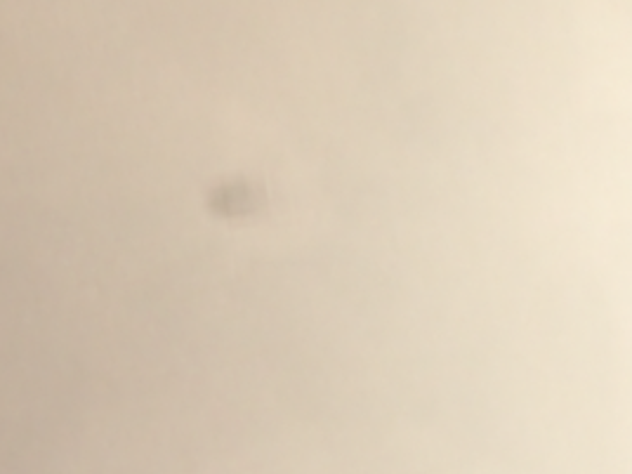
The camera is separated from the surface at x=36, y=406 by 107mm.
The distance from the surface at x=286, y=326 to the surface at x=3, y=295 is 16mm.
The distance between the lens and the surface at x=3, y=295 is 108mm.
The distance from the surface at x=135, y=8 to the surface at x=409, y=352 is 25mm.
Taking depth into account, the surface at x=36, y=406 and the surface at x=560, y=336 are 29mm apart.
